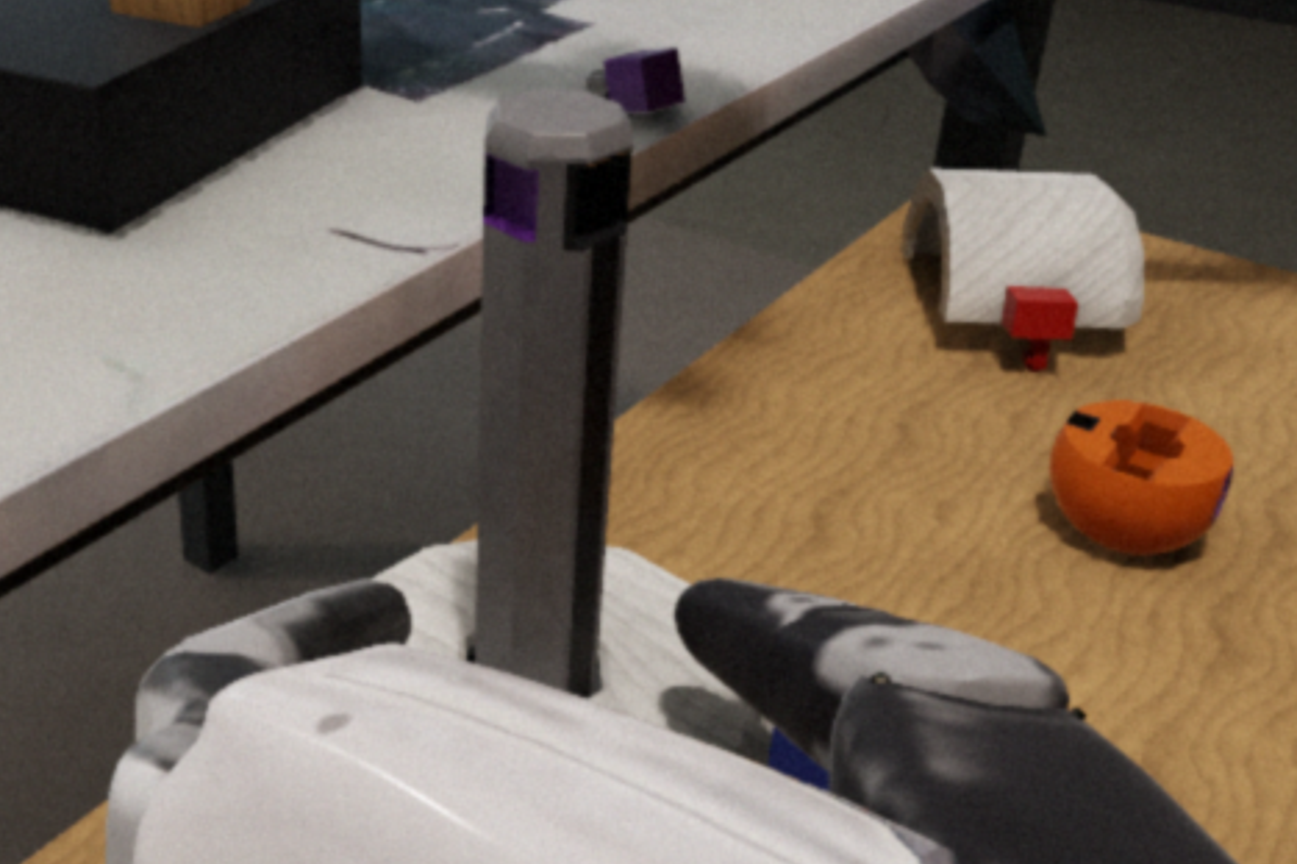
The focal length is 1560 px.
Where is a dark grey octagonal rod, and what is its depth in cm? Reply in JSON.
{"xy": [534, 615], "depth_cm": 21.9}
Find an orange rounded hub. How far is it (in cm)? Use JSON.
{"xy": [1159, 454], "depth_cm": 45.6}
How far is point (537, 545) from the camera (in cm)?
21.3
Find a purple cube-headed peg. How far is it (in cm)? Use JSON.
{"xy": [654, 73], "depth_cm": 47.4}
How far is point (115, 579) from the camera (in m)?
1.510
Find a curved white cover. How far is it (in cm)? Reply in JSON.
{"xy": [1048, 251], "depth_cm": 53.1}
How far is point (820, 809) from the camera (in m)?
0.115
